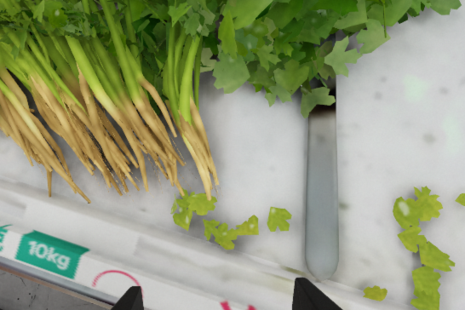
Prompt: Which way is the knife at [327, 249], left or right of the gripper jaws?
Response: Right

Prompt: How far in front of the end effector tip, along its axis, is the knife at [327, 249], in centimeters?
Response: About 8.4cm

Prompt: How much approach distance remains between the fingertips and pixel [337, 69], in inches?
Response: About 5.1in

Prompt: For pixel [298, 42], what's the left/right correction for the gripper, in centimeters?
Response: Right: 4.9cm

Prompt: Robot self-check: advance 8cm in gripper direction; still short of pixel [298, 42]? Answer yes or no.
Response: Yes

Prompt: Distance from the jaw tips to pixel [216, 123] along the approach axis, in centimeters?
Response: About 13.7cm

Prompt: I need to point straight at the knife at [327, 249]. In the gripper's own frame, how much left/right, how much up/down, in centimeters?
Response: Right: 6.5cm, down: 4.8cm

